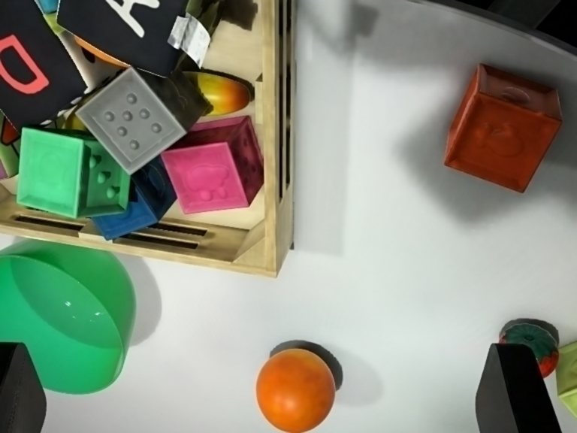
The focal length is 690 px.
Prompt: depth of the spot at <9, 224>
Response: From the viewpoint of this photo, the spot at <9, 224> is 57.5 cm away.

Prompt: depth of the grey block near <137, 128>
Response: From the viewpoint of this photo, the grey block near <137, 128> is 44.7 cm away.

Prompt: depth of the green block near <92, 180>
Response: From the viewpoint of this photo, the green block near <92, 180> is 46.7 cm away.

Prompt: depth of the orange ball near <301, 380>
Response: From the viewpoint of this photo, the orange ball near <301, 380> is 58.2 cm away.

